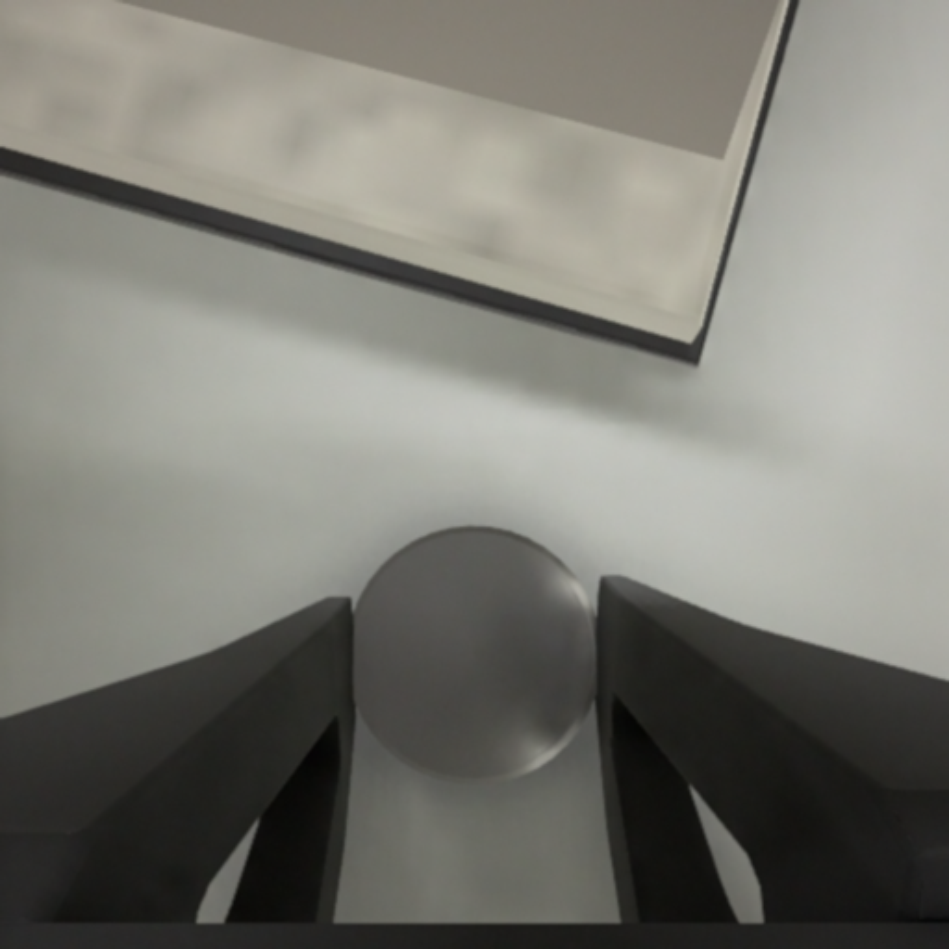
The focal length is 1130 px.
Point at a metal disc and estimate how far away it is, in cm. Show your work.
Position in the image: (506, 666)
Endpoints: (475, 526), (475, 784)
Span in the image = 784 − 526 = 258 px
Actual span ≈ 2.8 cm
Distance from the camera = focal length × actual span / span in the image = 1130 × 2.8 / 258 = 12.3 cm
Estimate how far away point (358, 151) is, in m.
0.130
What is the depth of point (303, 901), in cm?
10.1
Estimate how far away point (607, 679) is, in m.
0.113
